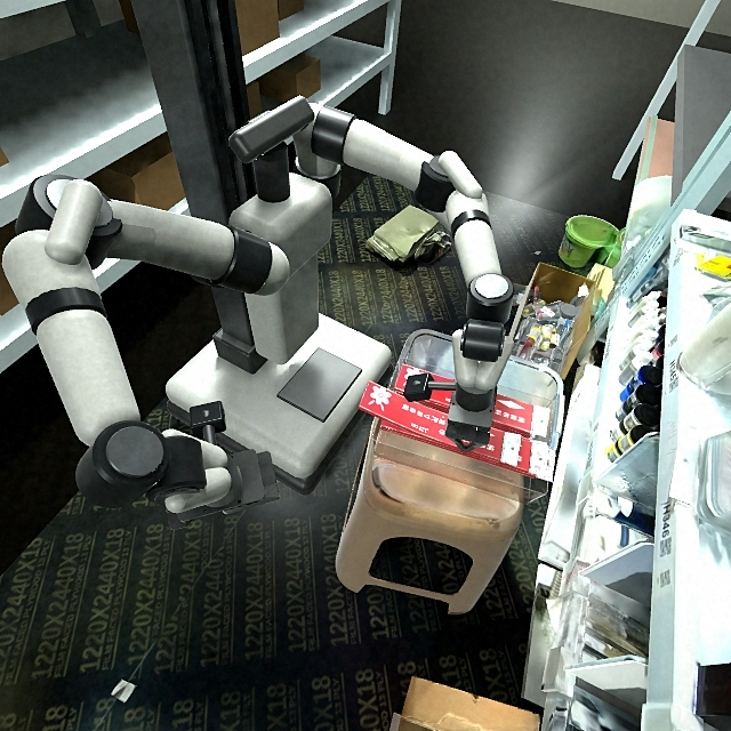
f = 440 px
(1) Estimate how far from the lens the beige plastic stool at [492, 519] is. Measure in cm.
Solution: 74.2 cm.
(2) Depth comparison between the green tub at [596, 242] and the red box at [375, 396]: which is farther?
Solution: The green tub.
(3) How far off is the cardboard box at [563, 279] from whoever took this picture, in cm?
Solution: 155.4 cm.
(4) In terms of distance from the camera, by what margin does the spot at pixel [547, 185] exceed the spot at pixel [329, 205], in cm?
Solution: 143.9 cm.
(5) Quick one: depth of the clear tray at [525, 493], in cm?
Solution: 72.5 cm.
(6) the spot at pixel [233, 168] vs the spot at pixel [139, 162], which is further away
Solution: The spot at pixel [139, 162].
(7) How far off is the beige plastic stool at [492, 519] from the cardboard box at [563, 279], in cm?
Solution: 109.8 cm.
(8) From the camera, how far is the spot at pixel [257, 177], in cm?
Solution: 76.1 cm.
